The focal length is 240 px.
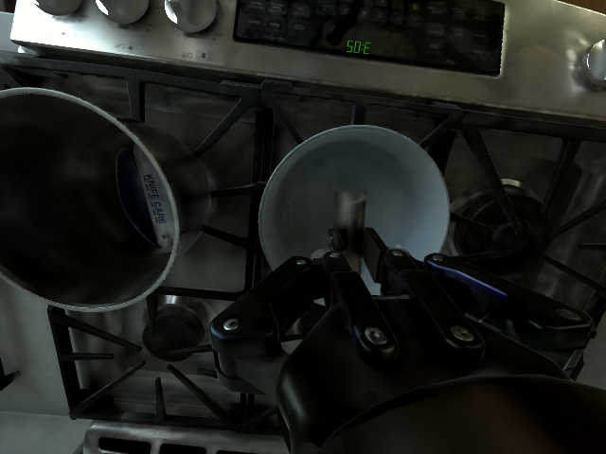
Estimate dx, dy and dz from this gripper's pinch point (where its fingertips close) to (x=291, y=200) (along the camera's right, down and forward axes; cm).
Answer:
(-4.6, -4.0, 10.5)

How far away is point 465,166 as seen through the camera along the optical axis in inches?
13.55

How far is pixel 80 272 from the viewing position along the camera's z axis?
24.0cm

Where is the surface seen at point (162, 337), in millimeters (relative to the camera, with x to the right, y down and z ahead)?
(-222, 174, 385)

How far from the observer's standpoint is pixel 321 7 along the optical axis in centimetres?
26.4

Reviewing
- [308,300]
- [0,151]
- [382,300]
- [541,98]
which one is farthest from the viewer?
[541,98]

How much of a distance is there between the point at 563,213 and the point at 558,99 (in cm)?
18.5

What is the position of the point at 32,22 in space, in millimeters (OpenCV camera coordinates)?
(-281, -213, 254)

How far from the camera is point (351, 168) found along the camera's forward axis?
269 millimetres

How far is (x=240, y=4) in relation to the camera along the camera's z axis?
26.1 cm

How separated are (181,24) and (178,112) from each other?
10.4 centimetres

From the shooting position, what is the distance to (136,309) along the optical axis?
416 mm

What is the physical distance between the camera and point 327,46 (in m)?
0.262

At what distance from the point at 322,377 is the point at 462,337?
0.042m

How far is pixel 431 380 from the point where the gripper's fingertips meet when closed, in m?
0.112

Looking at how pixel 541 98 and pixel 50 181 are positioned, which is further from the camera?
pixel 541 98

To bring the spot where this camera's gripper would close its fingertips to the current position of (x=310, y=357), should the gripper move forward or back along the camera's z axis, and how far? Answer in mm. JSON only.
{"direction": "back", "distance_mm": 100}

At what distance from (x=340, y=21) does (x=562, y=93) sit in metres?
0.258

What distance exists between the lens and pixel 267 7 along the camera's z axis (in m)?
0.262

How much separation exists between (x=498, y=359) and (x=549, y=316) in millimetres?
31

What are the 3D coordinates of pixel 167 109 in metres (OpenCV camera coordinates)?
(-0.181, -0.157, 0.325)

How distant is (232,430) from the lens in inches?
15.78

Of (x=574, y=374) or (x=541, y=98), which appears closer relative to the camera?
(x=541, y=98)

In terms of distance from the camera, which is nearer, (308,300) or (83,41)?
(308,300)

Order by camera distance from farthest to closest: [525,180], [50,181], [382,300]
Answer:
[525,180]
[50,181]
[382,300]

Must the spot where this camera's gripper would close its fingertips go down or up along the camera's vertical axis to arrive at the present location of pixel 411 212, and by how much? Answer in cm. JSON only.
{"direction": "up", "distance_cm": 2.6}

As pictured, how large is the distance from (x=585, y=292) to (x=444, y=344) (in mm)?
480
